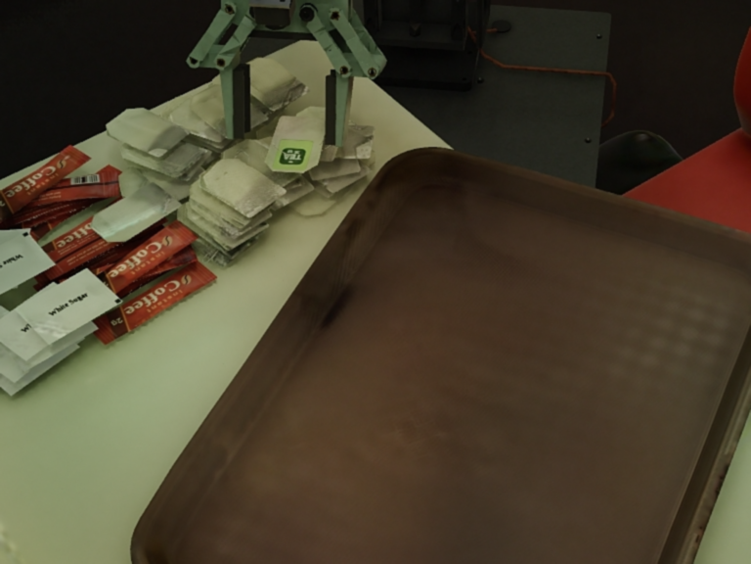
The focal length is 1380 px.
How wide is the sugar sachet located at [79, 298] from the gripper's point of view in metres?
0.057
How much distance lies between the coffee stick located at [193, 281] and the white tea bag located at [301, 149], point to point in metres?
0.128
